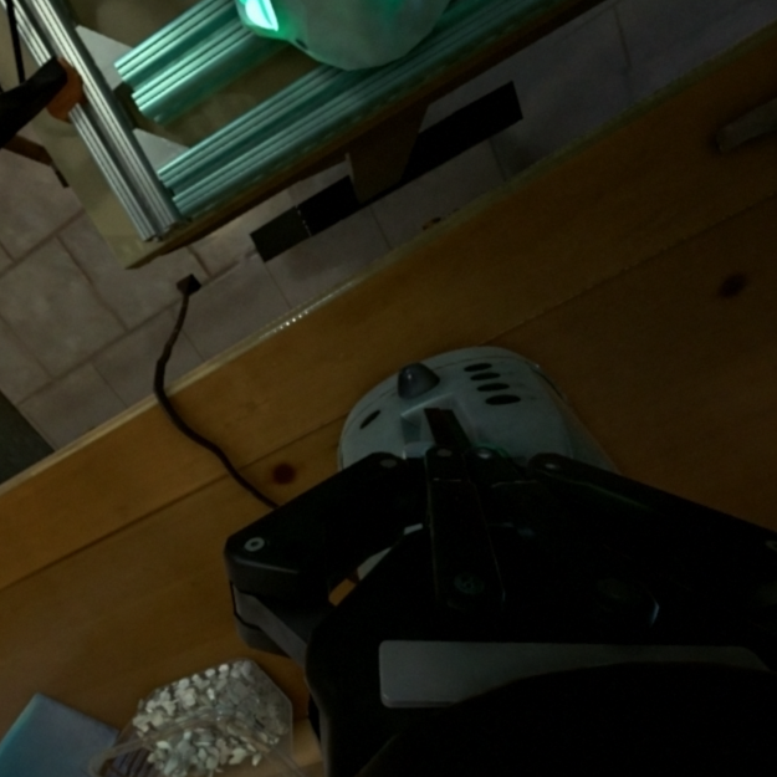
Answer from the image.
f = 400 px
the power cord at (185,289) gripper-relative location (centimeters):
24.5 to the left, 1.9 up, 35.3 forward
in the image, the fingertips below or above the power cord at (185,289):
below
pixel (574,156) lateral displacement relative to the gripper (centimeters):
9.6 to the right
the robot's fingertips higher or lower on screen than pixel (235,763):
higher
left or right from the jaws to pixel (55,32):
left
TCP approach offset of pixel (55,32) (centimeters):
24.4
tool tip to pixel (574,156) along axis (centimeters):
13.6
